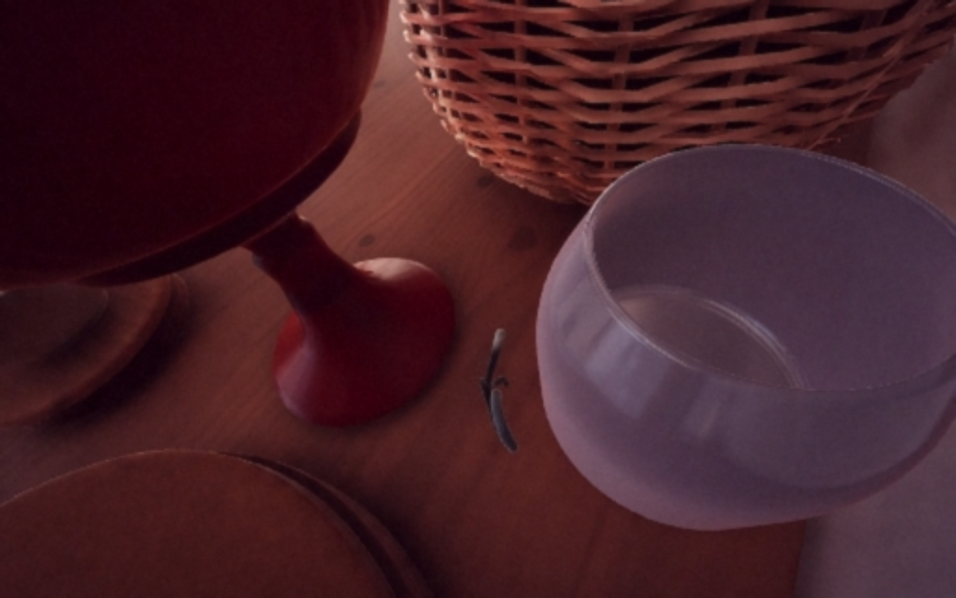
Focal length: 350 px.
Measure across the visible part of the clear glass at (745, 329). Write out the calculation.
Real size: about 7.4 cm
Edges: (745, 144), (745, 526)
Apparent size = 526 - 144 = 382 px
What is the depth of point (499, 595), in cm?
9.4
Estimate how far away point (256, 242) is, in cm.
9.2
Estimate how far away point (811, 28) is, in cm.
8.7
